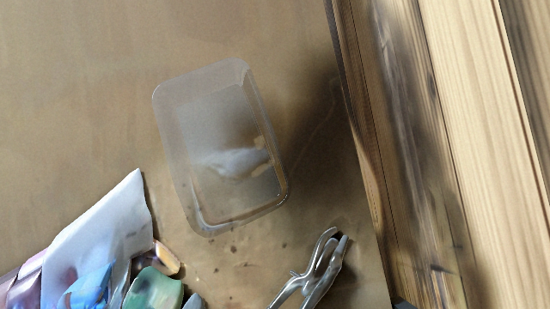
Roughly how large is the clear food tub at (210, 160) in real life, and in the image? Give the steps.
Actual span ≈ 18.6 cm
Opposite edges: (191, 71), (248, 223)
Span in pixels = √((248 - 191)² + (223 - 71)²) = 162 px
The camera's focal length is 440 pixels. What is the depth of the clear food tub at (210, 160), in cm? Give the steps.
Depth = focal length × actual span / span in pixels = 440 × 18.6 / 162 = 50.5 cm
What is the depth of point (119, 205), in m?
0.520
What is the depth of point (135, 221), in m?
0.517
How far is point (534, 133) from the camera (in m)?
0.317
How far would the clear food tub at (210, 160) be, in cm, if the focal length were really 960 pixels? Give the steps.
Depth = focal length × actual span / span in pixels = 960 × 18.6 / 162 = 110.2 cm
